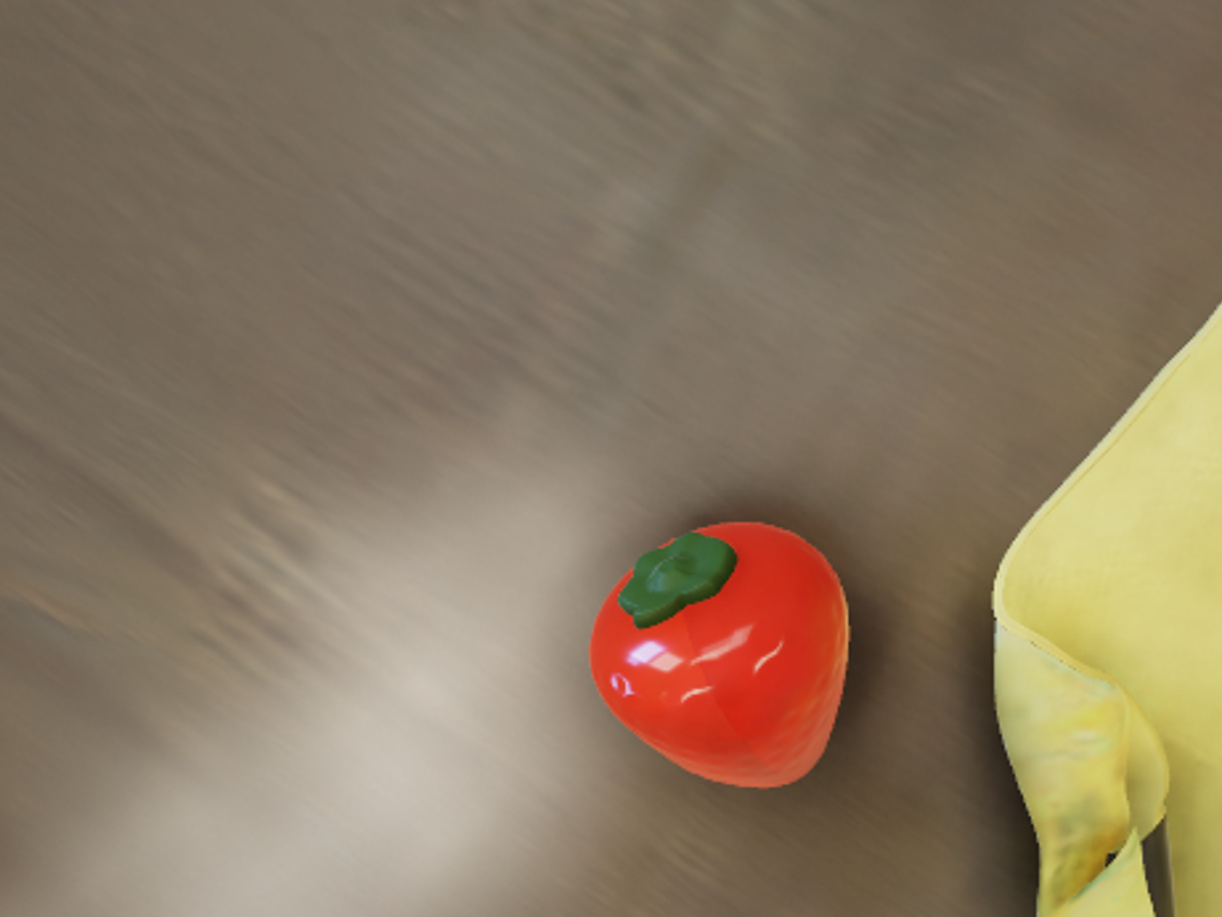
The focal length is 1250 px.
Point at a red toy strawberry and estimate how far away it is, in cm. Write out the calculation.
Position in the image: (701, 629)
Edges: (694, 773), (745, 522)
Size in pixels = √((745 - 694)² + (773 - 522)²) = 256 px
Actual size ≈ 4.0 cm
Distance = focal length · actual size / size in pixels = 1250 · 4.0 / 256 = 19.5 cm
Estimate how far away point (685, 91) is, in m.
0.20
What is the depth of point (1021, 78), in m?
0.19
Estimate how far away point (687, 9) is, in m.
0.20
